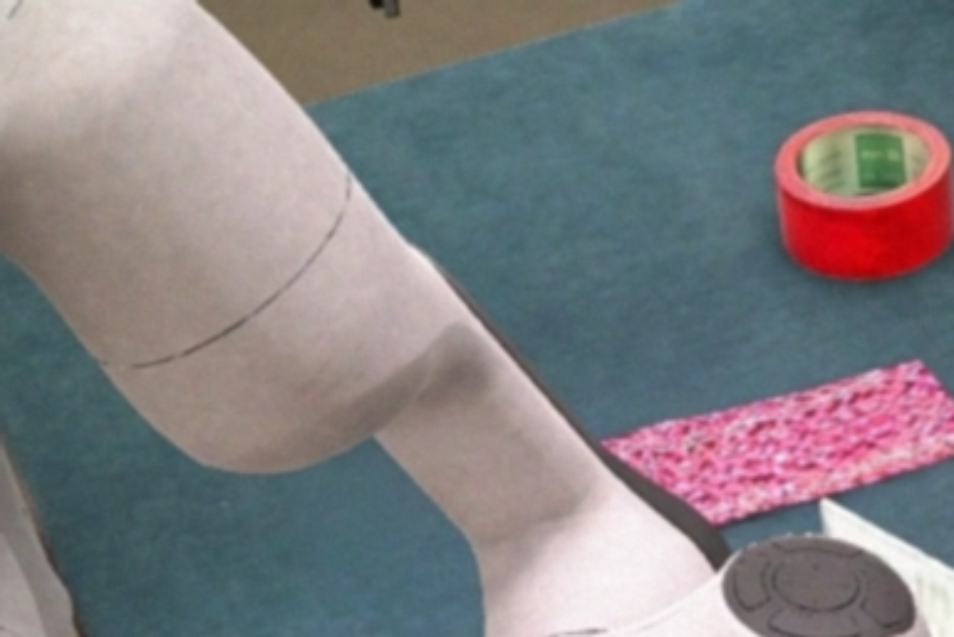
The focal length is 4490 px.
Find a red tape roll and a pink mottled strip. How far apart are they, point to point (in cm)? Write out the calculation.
Red tape roll: pixel (846, 147), depth ≈ 257.7 cm
Pink mottled strip: pixel (903, 430), depth ≈ 241.5 cm
Gap across the image ≈ 17.0 cm
Depth gap = 257.7 - 241.5 = 16.2 cm
Total distance = √(gap across the image² + depth gap²) = √(17.0² + 16.2²) = 23.5 cm
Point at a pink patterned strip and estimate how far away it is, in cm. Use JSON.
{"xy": [717, 487], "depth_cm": 238.8}
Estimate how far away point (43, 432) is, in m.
2.487
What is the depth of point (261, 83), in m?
1.522
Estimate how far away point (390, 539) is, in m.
2.383
